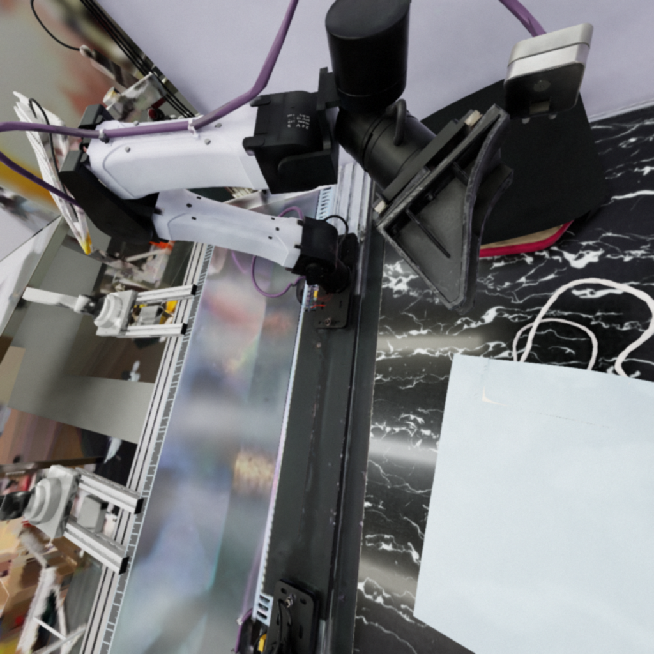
Prompt: how far away is the spot at (254, 158) from the spot at (644, 169)
(in metres) Just the number.
Response: 0.537

Prompt: Tell me which of the spot at (644, 169) and the spot at (593, 377) is more distant from the lens.
Response: spot at (644, 169)

Prompt: Checking: how far is the spot at (556, 231) from the spot at (253, 64), in metres? Just the number.
Response: 0.569

Prompt: Tell me the distance from the viewpoint to the spot at (556, 231). (in metres) Just the number.
Response: 0.409

Prompt: The spot at (257, 244) is how far from the camera, in metres? Just the number.
Response: 0.414

Prompt: Out of the spot at (430, 212) and the spot at (254, 158), which one is the farther away?
Response: spot at (254, 158)

Prompt: So how far away from us is the spot at (253, 64) in this picture, in metres? Just the number.
Response: 0.496

Prompt: Find the distance between the spot at (430, 212) and the spot at (593, 377). (in metres) Just the number.
Response: 0.212

